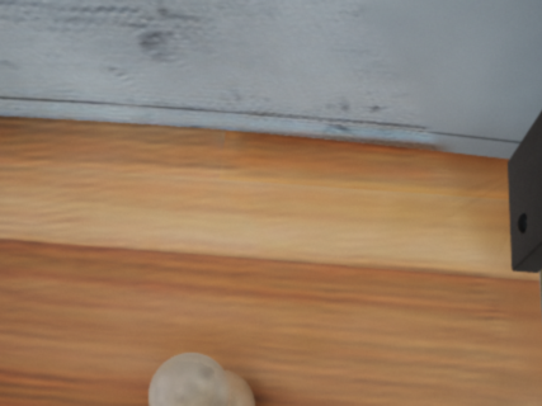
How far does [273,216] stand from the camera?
0.760 ft

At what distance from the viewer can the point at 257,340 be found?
21.6 cm

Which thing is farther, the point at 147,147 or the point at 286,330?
the point at 147,147

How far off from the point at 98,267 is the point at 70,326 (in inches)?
0.88

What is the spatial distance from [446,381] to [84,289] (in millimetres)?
126

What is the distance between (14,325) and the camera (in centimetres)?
22.3

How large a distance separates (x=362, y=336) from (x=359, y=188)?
0.054 metres

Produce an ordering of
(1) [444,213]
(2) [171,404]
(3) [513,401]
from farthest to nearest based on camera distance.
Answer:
(1) [444,213] → (3) [513,401] → (2) [171,404]

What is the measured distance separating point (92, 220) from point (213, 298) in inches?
2.15

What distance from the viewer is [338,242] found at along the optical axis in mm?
227

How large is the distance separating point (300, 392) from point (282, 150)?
88 millimetres

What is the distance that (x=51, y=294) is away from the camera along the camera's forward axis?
0.226 meters

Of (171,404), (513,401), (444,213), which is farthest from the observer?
(444,213)

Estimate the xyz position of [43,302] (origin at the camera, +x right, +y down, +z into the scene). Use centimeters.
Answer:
(-7.9, 3.5, 22.5)

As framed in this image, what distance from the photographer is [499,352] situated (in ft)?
0.688

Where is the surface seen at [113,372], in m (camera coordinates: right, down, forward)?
(-0.052, 0.056, 0.215)

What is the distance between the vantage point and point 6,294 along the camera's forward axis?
0.745 ft

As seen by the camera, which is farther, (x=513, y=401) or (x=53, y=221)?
(x=53, y=221)

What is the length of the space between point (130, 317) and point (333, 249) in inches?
2.91

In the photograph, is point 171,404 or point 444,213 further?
point 444,213

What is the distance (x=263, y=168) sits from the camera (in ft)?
0.784

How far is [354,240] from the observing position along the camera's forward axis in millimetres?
227

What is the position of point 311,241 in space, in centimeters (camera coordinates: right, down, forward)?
(1.4, 1.4, 22.7)
